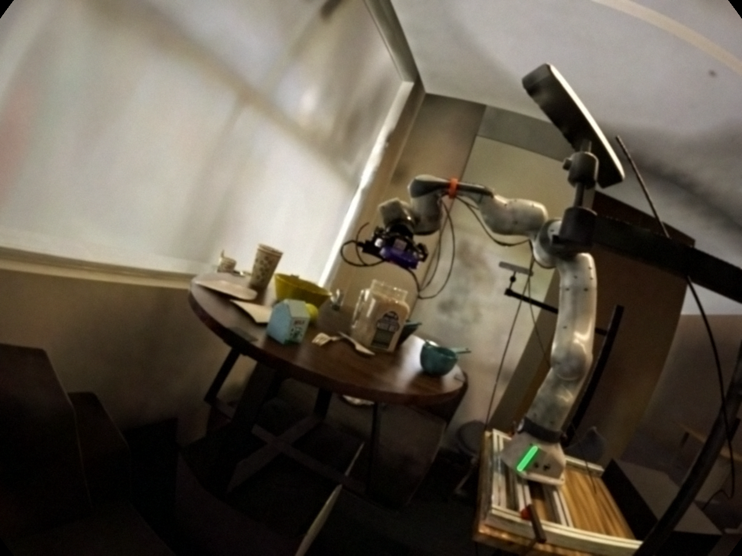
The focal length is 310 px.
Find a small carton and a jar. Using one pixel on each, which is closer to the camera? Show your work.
Small carton: pixel (286, 313), depth ≈ 52.4 cm
Jar: pixel (389, 314), depth ≈ 69.2 cm
Depths: 52.4 < 69.2
Answer: small carton
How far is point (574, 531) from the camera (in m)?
0.432
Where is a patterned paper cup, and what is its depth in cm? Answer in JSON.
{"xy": [265, 253], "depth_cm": 89.8}
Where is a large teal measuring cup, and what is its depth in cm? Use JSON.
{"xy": [426, 358], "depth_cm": 66.8}
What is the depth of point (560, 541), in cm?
42.3
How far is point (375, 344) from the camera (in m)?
0.692
